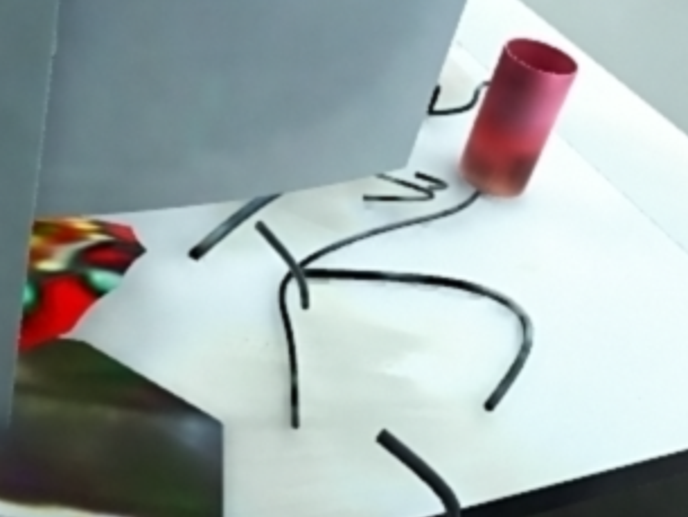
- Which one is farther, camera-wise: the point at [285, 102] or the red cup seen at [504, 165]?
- The red cup seen at [504, 165].
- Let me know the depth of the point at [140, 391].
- 624 millimeters.
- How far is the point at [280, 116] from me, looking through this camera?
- 584 millimeters.
